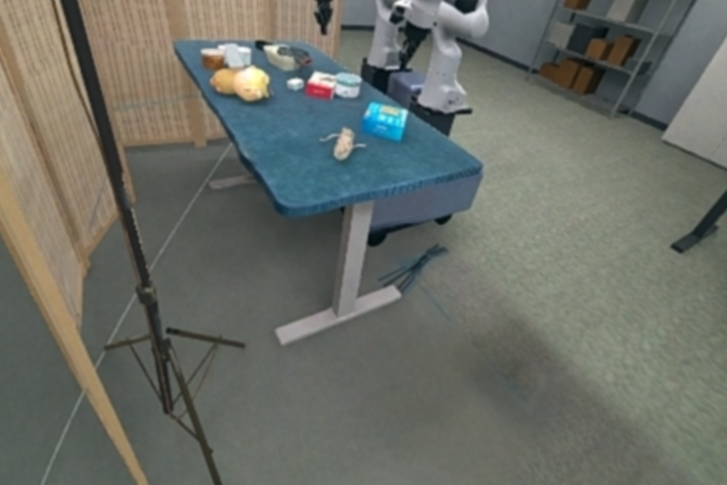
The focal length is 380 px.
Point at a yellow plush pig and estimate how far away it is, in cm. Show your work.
Location: (251, 79)
Endpoints: (210, 83), (268, 83)
Size in the image = 268 - 210 = 58 px
True size: about 20.8 cm
Depth = focal length * true size / size in the image = 380 * 20.8 / 58 = 136.3 cm
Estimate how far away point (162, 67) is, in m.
2.112
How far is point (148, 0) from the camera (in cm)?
190.9
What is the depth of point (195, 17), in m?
2.058
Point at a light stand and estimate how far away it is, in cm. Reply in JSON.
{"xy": [88, 73], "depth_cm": 54.3}
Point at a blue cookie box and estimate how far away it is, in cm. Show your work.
Location: (380, 119)
Endpoints: (364, 116), (404, 125)
Size in the image = sqrt((404 - 364)^2 + (125 - 116)^2) = 41 px
True size: about 13.7 cm
Depth = focal length * true size / size in the image = 380 * 13.7 / 41 = 127.0 cm
